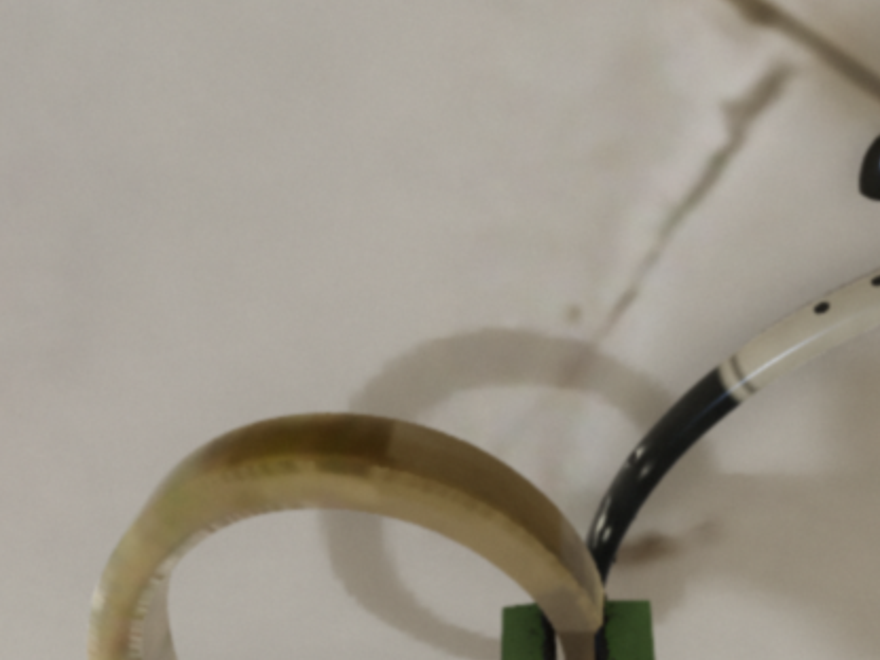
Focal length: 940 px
end effector lateral offset to the small black cylinder seen at (874, 176) (mm; positive means right): +50
depth to the small black cylinder seen at (874, 176) (mm): 161
wrist image vertical delta from the tool axis to the small black cylinder seen at (874, 176) (mm; positive means down): -73
